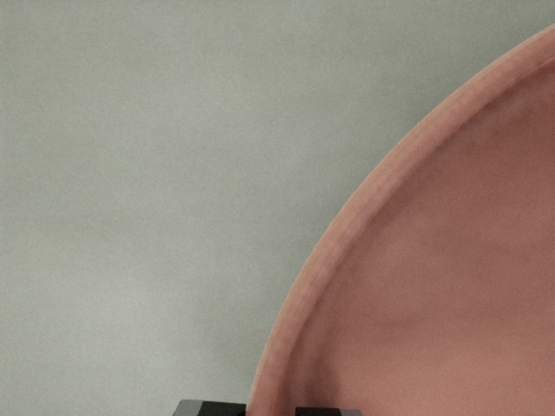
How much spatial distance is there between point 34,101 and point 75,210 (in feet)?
0.113

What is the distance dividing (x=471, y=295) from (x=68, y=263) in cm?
12.3

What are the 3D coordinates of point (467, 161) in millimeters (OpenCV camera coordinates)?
(41, -10, 74)

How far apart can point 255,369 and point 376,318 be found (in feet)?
0.284

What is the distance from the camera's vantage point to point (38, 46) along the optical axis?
0.321 feet

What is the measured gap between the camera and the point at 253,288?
13.6 cm

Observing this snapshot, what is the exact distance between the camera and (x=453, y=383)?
9.1 cm

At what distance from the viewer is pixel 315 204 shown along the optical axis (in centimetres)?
13.1

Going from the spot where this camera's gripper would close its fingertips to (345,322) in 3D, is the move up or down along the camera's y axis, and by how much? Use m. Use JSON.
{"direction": "up", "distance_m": 0.026}

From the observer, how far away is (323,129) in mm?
123

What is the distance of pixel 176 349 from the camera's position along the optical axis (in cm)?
13.7

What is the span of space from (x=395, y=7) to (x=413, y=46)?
15 mm

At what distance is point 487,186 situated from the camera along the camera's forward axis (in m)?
0.076

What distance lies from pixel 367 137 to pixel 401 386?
0.083 m

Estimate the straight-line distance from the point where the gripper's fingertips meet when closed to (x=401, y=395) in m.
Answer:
0.036

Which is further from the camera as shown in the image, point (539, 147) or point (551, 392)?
point (551, 392)

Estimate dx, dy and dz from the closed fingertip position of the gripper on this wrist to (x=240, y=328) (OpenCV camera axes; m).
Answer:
(-0.013, -0.004, 0.060)

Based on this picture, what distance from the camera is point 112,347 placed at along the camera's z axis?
0.131 m

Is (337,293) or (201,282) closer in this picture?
(337,293)

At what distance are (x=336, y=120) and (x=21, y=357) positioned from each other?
142 millimetres

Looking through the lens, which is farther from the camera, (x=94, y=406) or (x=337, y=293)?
(x=94, y=406)

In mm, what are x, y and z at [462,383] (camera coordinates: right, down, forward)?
(49, 47, 92)

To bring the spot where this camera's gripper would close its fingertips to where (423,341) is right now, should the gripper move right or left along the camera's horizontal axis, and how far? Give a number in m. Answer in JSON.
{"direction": "right", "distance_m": 0.038}

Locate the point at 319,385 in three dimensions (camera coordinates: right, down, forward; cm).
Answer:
(1.0, 4.3, 8.4)

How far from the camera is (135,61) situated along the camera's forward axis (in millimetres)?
104

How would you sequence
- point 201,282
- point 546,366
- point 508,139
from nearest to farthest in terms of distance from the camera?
point 508,139 < point 546,366 < point 201,282

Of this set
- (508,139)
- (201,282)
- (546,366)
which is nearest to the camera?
(508,139)
